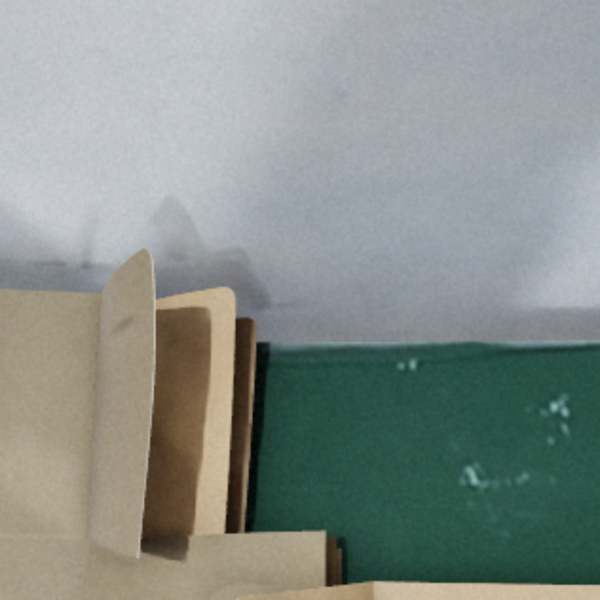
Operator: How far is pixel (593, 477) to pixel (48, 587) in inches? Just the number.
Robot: 7.9
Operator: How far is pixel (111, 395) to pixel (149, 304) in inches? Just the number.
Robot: 1.5
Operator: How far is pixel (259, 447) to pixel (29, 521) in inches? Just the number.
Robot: 3.3
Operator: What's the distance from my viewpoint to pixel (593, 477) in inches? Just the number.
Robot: 7.1
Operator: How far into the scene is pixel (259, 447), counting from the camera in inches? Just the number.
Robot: 7.9
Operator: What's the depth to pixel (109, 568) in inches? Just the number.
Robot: 6.8
